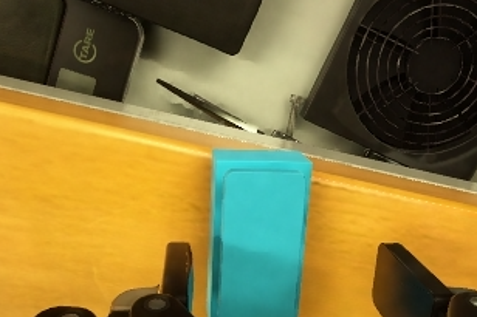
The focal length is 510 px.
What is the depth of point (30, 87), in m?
0.222
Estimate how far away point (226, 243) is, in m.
0.167
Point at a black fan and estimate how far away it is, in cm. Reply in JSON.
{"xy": [440, 84], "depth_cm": 32.5}
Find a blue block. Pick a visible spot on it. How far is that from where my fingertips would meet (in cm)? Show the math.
Where the fingertips would meet: pixel (281, 262), depth ≈ 16.8 cm
Blue block: pixel (259, 302), depth ≈ 17.5 cm
Ahead = object depth - fingertip depth = 17.5 - 16.8 = 0.7 cm
Right of the fingertips ≈ -0.7 cm
Down from the fingertips ≈ 1.4 cm
Distance = sqrt(ahead^2 + right^2 + down^2) = sqrt(0.7^2 + (-0.7)^2 + 1.4^2) = 1.7 cm
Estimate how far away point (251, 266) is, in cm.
17.0
